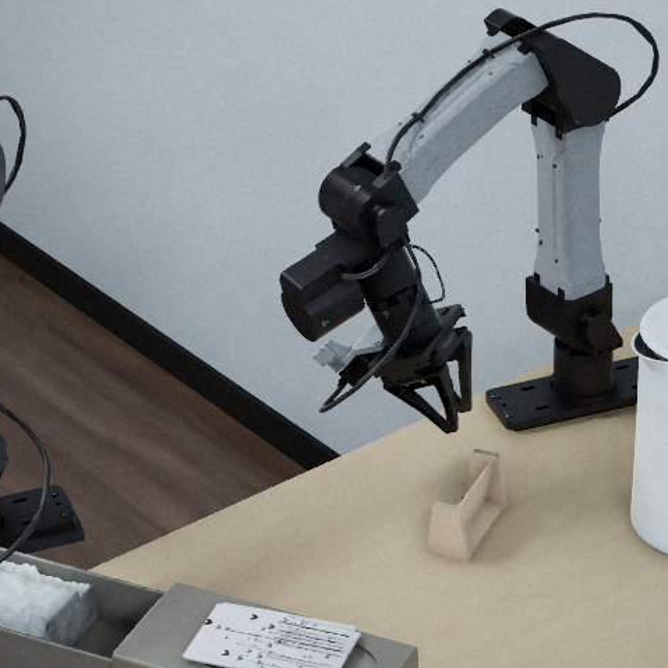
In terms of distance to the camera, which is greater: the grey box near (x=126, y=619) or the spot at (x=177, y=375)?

The spot at (x=177, y=375).

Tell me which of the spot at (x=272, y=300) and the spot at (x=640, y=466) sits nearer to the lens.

The spot at (x=640, y=466).

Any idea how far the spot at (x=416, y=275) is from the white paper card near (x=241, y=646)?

0.4 m.

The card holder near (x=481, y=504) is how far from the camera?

2.5 m.

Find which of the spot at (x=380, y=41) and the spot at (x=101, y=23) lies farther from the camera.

The spot at (x=101, y=23).

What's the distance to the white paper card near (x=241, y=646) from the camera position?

2.2 m.

